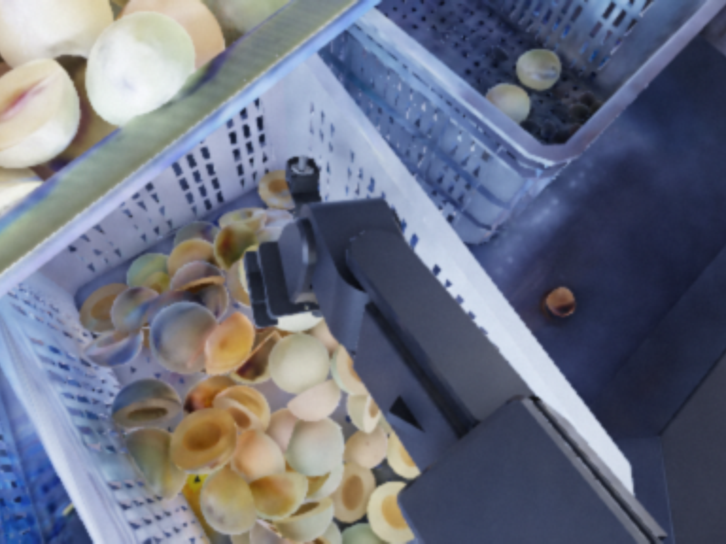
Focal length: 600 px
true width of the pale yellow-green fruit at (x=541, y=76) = 2.3 in
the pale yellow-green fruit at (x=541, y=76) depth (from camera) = 34.0 in
